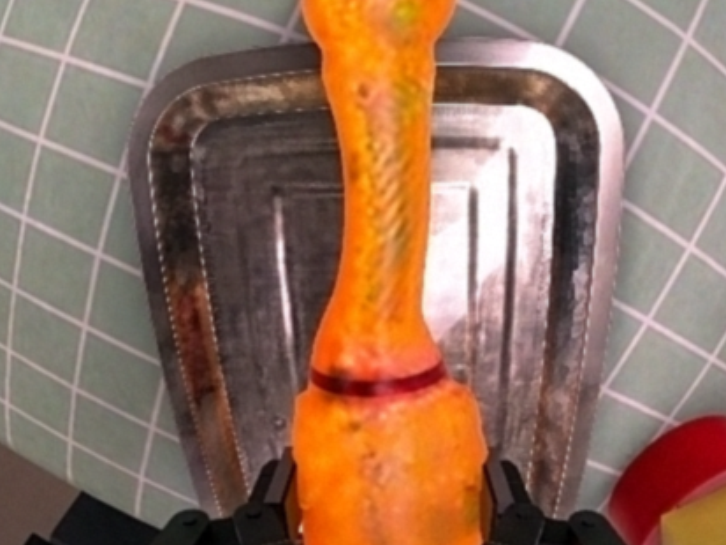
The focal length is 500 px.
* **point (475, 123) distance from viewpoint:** 179 mm
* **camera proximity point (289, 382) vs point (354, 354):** Point (354, 354)
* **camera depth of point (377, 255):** 136 mm
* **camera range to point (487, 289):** 196 mm
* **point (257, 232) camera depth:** 196 mm
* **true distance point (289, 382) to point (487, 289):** 95 mm
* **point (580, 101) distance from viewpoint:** 160 mm
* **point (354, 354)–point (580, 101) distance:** 119 mm
